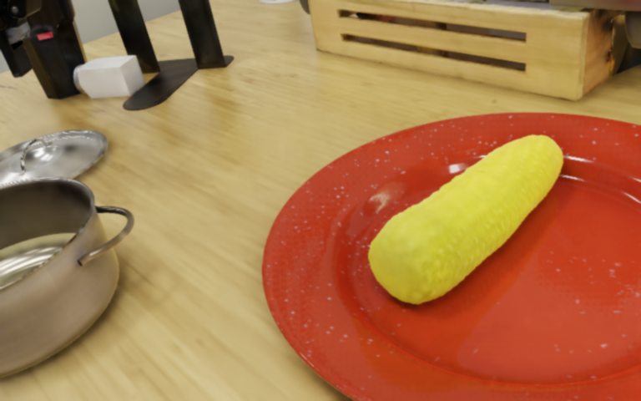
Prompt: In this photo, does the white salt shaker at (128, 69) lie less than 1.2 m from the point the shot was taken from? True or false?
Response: True.

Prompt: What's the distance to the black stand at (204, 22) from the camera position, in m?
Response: About 0.633 m.

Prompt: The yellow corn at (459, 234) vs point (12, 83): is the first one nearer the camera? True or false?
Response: True.

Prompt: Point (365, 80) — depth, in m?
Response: About 0.556 m.

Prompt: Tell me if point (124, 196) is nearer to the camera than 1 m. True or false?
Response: True.

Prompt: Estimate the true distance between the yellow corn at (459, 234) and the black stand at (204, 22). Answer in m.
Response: About 0.456 m.

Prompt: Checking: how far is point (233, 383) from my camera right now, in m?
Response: About 0.270 m.

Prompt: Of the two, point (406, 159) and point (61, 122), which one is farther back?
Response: Point (61, 122).

